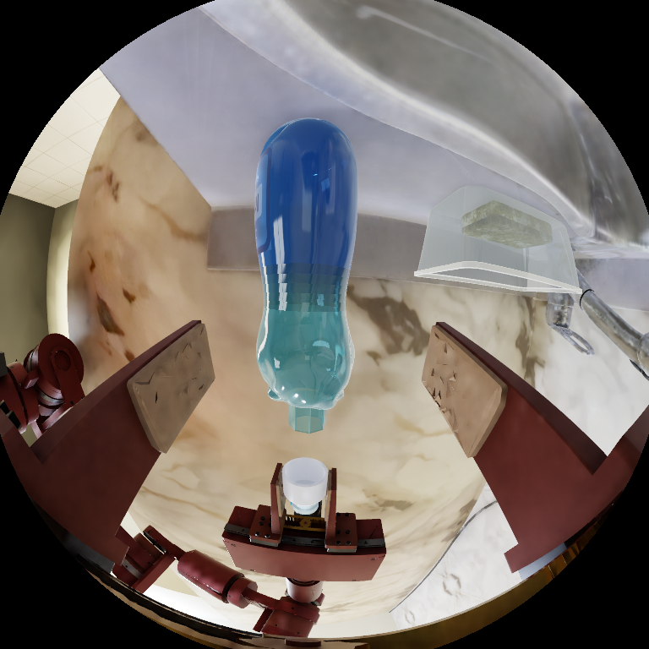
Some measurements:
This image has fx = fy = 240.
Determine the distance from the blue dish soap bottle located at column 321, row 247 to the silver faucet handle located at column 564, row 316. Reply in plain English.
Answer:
The segment joining the blue dish soap bottle located at column 321, row 247 and the silver faucet handle located at column 564, row 316 has a length of 0.346 m.
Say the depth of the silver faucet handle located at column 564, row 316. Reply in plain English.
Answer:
Seen from the camera, the silver faucet handle located at column 564, row 316 lies at a depth of 0.204 m.
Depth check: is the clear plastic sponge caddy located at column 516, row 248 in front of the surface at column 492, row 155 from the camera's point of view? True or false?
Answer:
false
